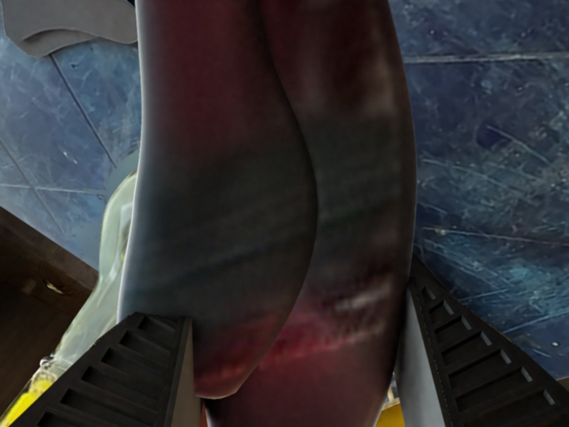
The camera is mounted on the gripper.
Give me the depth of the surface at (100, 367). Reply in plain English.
10.6 cm, roughly.
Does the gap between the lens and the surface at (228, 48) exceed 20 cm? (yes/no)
No.
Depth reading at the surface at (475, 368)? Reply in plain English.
The depth is 10.7 cm.
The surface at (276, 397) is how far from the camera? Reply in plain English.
Its depth is about 12.4 cm.
